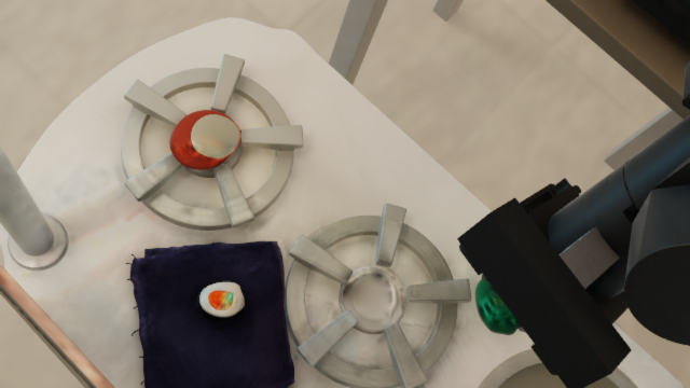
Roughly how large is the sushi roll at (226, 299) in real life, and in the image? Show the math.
Actual size ~ 3.3 cm
Opposite edges: (200, 313), (243, 291)
Size in the image = sqrt((243 - 200)**2 + (313 - 291)**2) = 48 px
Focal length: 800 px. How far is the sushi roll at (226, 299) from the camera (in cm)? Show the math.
Distance = focal length * actual size / size in the image = 800 * 3.3 / 48 = 55.0 cm
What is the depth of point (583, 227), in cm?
42.9
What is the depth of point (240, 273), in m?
0.589
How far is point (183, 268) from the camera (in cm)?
58.2
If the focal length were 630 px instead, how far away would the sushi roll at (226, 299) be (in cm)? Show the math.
Distance = focal length * actual size / size in the image = 630 * 3.3 / 48 = 43.3 cm
